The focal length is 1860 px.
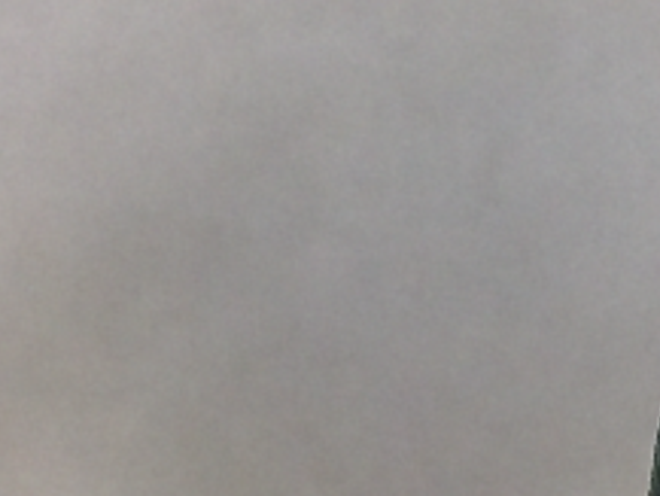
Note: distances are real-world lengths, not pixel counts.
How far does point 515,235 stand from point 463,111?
0.060 feet

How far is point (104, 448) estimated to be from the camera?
26.5 cm

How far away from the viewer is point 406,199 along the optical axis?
0.832 feet

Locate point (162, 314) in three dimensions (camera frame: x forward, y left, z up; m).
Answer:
(0.260, 0.023, -0.009)

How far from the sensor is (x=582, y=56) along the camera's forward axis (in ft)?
0.812

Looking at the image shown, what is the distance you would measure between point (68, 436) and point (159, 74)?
54mm

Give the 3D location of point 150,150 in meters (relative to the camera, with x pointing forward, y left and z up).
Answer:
(0.256, 0.025, 0.013)

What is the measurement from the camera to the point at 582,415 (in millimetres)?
257

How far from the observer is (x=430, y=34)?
0.249m

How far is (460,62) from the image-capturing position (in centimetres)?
24.9

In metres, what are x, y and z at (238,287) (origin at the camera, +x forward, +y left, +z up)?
(0.258, 0.013, -0.005)

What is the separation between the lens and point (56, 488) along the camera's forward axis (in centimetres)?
26.7

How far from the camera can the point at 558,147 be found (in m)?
0.250

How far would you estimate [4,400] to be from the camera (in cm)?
26.5
